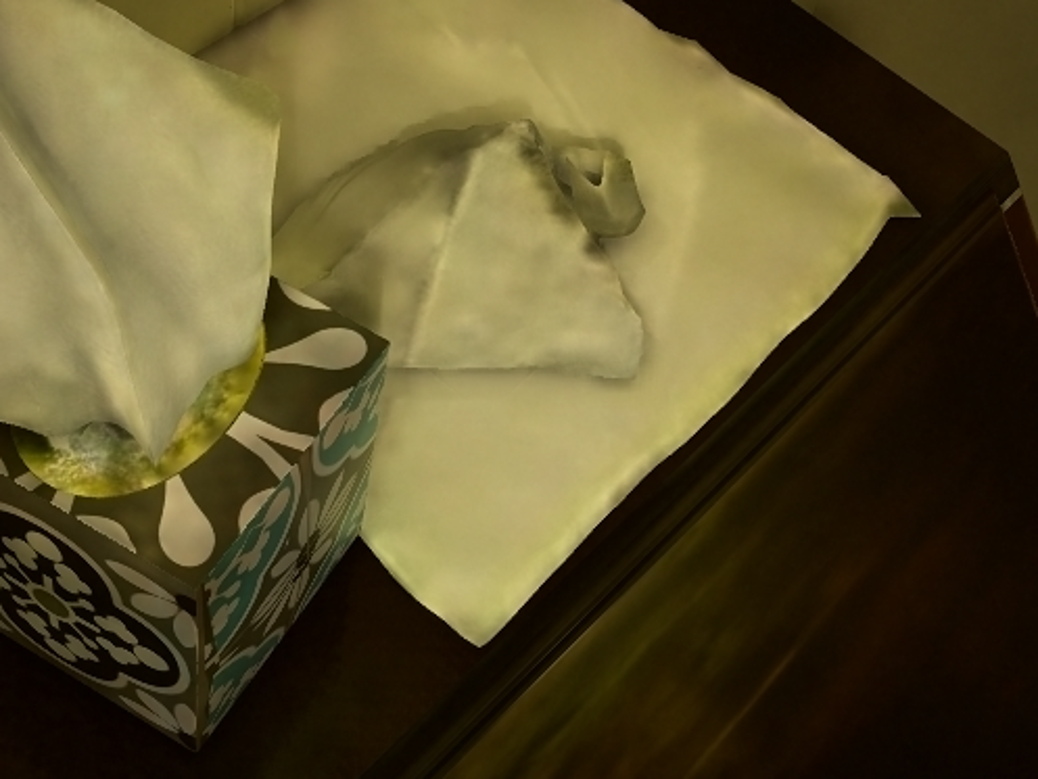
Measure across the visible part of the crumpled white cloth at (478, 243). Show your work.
True size: about 13.6 cm
Edge pixels: (277, 233), (603, 250)
Size in pixels = sqrt((603 - 277)^2 + (250 - 233)^2) = 326 px
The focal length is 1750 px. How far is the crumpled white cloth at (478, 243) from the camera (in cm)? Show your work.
Distance = focal length * true size / size in pixels = 1750 * 13.6 / 326 = 73.0 cm
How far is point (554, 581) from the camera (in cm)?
67.2
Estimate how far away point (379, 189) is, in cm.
72.6
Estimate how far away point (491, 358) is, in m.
0.716
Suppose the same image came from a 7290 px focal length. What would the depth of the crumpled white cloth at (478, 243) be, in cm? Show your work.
Distance = focal length * true size / size in pixels = 7290 * 13.6 / 326 = 304.1 cm
